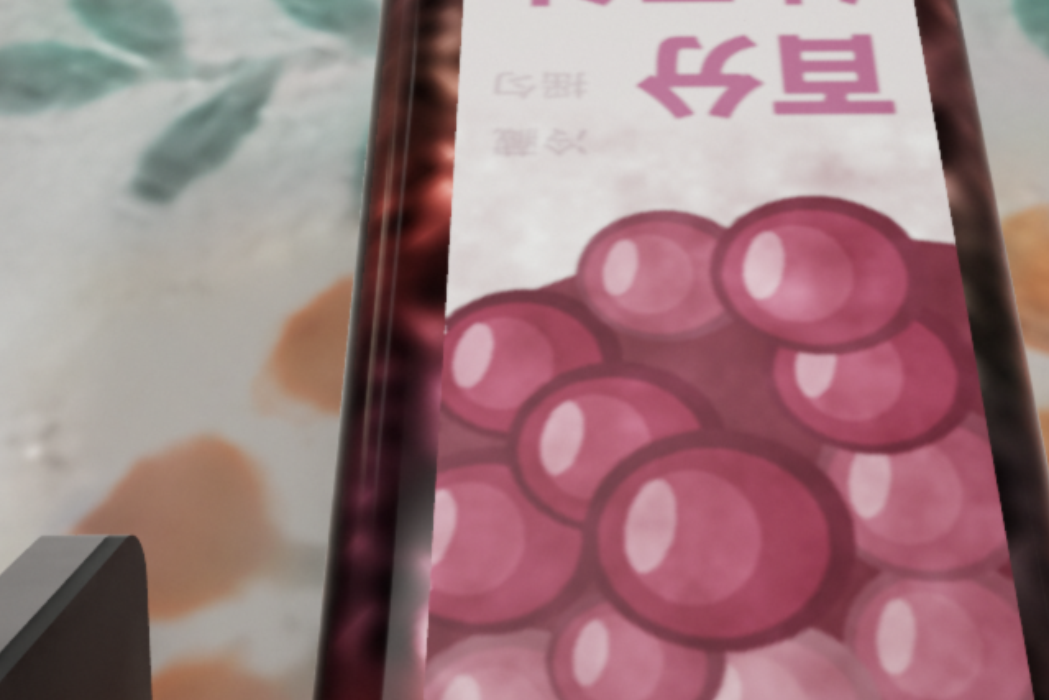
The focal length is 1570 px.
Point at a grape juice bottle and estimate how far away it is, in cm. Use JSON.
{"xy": [706, 598], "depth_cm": 10.9}
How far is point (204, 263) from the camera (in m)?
0.20
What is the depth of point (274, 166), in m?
0.20
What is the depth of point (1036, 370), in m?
0.19
